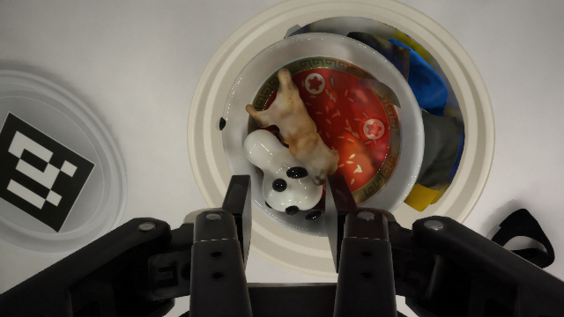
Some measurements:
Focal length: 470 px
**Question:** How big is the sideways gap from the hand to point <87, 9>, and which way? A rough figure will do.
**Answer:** Around 4 inches left.

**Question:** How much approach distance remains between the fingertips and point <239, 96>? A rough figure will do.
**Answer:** 1 inch from the fingertips.

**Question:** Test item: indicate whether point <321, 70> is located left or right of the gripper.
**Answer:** Going by the photo, right.

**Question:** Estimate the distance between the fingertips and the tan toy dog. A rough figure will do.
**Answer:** It's 1 inch.

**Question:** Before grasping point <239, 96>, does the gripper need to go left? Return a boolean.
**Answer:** True

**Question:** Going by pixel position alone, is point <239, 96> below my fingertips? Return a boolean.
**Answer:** False.

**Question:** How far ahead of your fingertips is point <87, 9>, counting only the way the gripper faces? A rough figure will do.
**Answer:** Approximately 3 inches.

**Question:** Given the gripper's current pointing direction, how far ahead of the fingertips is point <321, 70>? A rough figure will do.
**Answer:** 1 inch along the approach axis.

